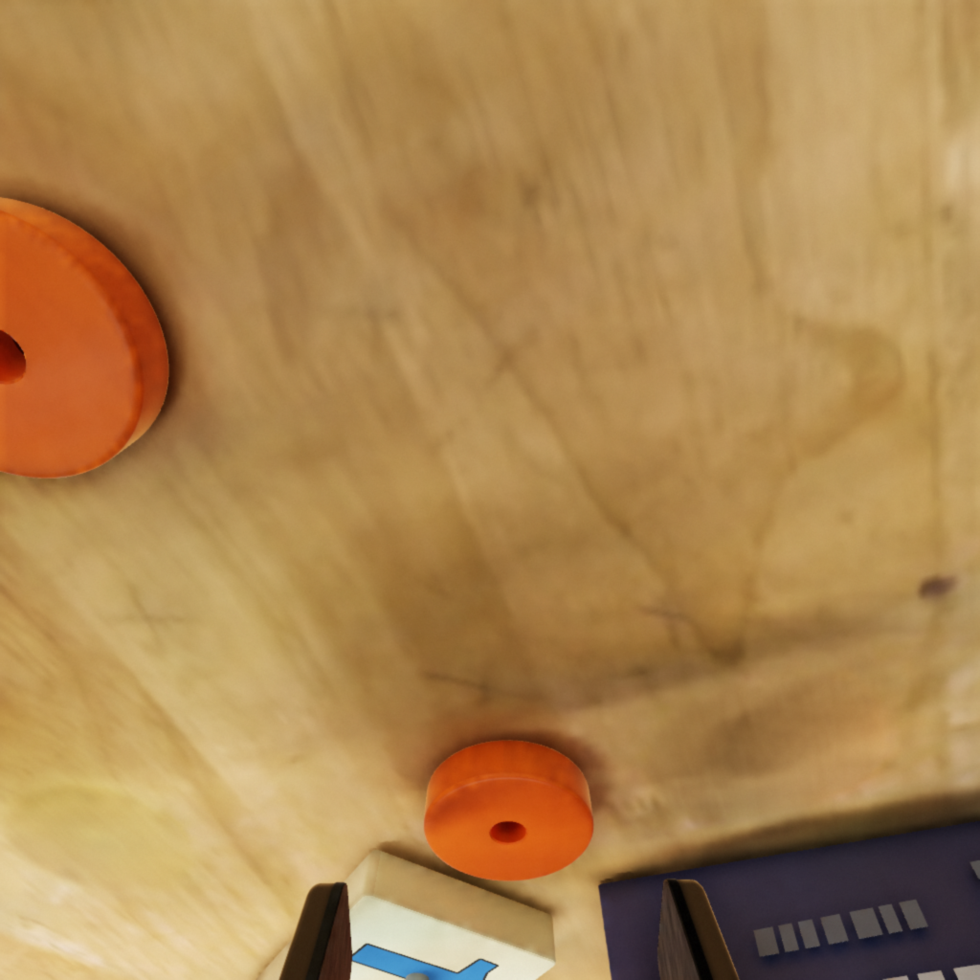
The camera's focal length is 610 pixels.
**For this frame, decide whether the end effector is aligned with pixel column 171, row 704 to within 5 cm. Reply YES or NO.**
NO

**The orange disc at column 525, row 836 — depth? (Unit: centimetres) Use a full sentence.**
The orange disc at column 525, row 836 has a depth from the camera of 12.9 cm.

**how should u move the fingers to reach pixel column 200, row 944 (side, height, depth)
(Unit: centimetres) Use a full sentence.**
From the current fingertip position, pixel column 200, row 944 is reached by moving 8.3 cm to the left, 5.9 cm down and 3.9 cm forward.

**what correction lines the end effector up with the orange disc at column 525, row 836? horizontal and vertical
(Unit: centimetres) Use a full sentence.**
Lining up the fingers on the orange disc at column 525, row 836 means moving them 0.5 cm to the right and 0.2 cm up.

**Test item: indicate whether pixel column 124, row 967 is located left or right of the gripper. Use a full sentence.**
The side of the gripper that pixel column 124, row 967 is on is the left.

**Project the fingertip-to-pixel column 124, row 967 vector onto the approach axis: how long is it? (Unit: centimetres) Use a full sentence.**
Depth-wise, along the approach, pixel column 124, row 967 lies in front of the fingers by 4.3 cm.

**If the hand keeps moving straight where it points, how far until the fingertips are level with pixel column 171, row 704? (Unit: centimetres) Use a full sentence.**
Pixel column 171, row 704 lies ahead of the gripper tips, along the gripper axis, by 1.7 cm.

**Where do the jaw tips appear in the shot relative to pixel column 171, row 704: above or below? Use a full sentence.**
The jaw tips appear below pixel column 171, row 704 in the shot.

